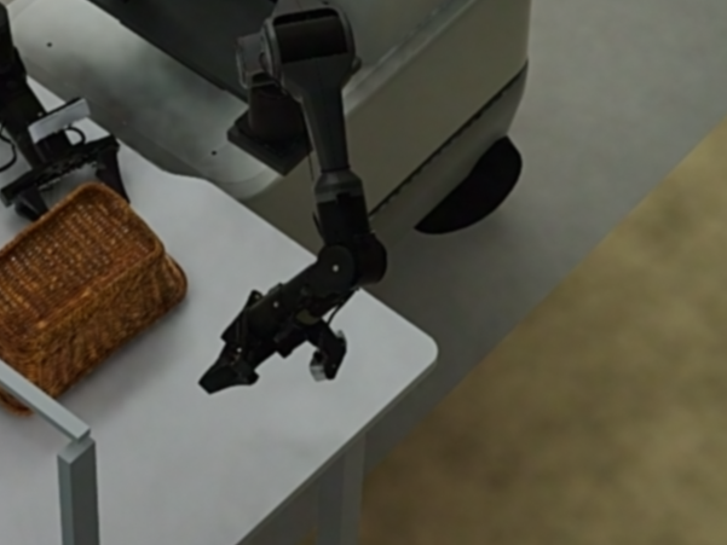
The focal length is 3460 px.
how far apart the surface at (32,464) and the brown wicker basket at (67,357)
(Unit: feet) Tell me briefly.
The distance is about 0.4 ft.
Guess how far the brown wicker basket at (67,357) is from the lens. (Unit: feet) Tell me briefly.
It's about 13.4 ft away.
Say the depth of the surface at (32,464). (Unit: feet) Tell me briefly.
It's about 13.3 ft away.
Which has more distance from the camera: the surface at (127,343) or the surface at (550,318)? Tell me briefly.
The surface at (550,318) is further away.
